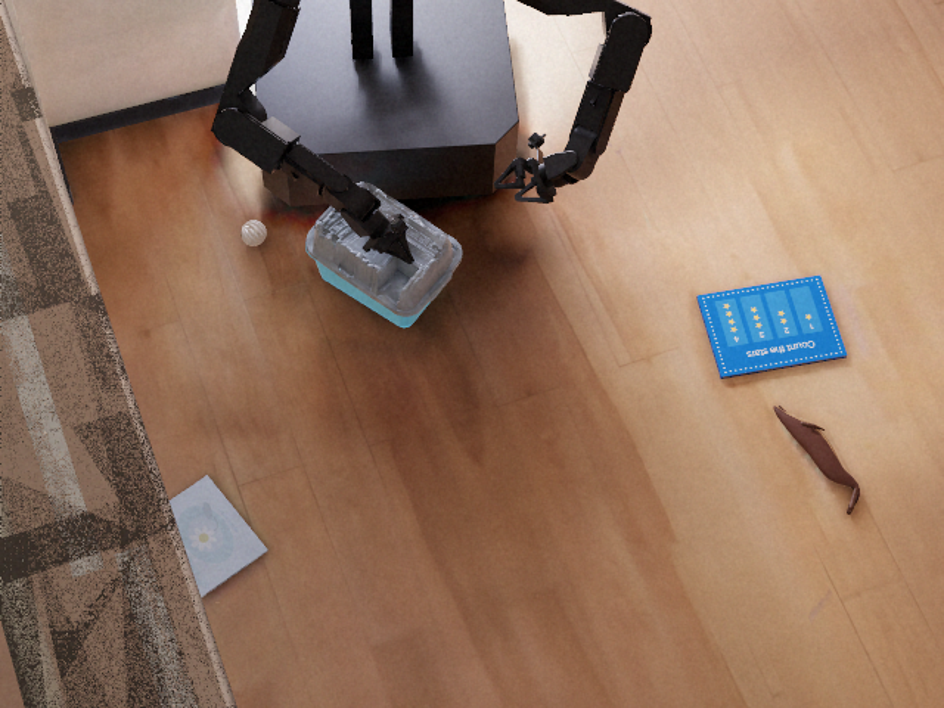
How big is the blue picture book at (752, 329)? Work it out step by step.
Actual size ≈ 30.8 cm
Opposite edges: (708, 337), (834, 315)
Size in the image = √((834 − 708)² + (337 − 315)²) = 128 px
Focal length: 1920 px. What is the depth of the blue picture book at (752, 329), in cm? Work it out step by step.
Distance = focal length × actual size / size in the image = 1920 × 30.8 / 128 = 462.0 cm
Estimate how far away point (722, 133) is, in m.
4.753
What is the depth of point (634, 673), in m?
4.084
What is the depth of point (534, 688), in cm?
406.2
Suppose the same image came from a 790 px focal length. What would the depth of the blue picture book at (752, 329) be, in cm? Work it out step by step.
Distance = focal length × actual size / size in the image = 790 × 30.8 / 128 = 190.1 cm
